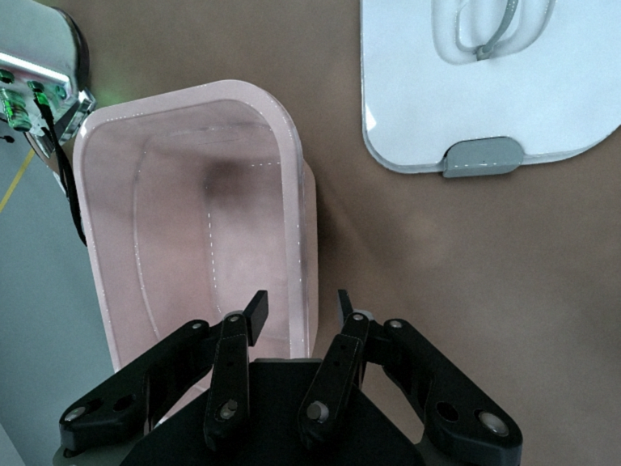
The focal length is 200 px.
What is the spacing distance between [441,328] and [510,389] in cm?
10.9

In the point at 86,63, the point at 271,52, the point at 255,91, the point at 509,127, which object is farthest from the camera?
the point at 86,63

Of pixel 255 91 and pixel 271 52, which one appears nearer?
pixel 255 91

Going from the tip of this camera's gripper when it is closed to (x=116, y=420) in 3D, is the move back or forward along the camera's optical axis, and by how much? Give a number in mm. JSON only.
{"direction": "back", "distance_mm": 99}

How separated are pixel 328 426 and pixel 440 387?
4.1 cm

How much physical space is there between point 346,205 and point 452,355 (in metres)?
0.244

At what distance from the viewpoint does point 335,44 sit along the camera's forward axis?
0.242 meters

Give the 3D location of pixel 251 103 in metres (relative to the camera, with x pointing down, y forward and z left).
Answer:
(-0.088, 0.134, 0.040)

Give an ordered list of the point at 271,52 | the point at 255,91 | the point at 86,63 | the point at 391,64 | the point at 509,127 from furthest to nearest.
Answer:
1. the point at 86,63
2. the point at 271,52
3. the point at 391,64
4. the point at 509,127
5. the point at 255,91

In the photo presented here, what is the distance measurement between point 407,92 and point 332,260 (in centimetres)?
22.0

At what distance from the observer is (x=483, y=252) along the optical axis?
0.234 m

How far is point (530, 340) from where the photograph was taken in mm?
234

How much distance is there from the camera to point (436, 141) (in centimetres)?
21.7

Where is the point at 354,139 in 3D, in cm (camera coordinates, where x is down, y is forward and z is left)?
(-12.0, 25.3, -5.7)

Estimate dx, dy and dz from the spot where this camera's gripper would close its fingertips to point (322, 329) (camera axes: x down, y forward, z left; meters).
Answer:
(0.097, 0.150, -0.023)

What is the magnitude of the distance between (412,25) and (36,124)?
660 millimetres

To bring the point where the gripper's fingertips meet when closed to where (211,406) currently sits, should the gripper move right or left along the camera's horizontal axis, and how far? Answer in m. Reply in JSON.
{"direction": "left", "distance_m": 0.024}

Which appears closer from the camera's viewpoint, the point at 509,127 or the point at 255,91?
the point at 255,91

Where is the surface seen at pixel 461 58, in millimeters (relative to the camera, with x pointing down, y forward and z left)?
(-184, 208, -159)

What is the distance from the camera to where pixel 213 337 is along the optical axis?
10.5 centimetres

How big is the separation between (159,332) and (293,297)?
241mm

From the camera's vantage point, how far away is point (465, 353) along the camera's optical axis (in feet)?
0.842

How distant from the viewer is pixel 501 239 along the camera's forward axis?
0.743ft

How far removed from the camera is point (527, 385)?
0.243 m

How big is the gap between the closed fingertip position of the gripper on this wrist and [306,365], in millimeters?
78

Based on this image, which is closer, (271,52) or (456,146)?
(456,146)

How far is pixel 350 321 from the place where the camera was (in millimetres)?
105
